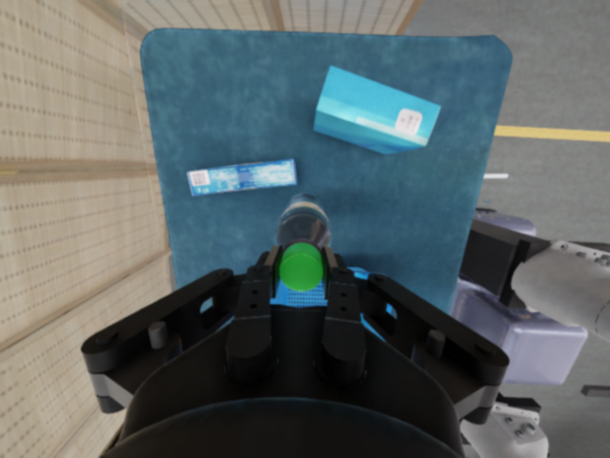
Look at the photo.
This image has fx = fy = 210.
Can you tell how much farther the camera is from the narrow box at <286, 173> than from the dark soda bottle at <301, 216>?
8.5 inches behind.

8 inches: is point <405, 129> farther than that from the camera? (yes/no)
Yes.

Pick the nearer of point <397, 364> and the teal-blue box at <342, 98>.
Looks like point <397, 364>.

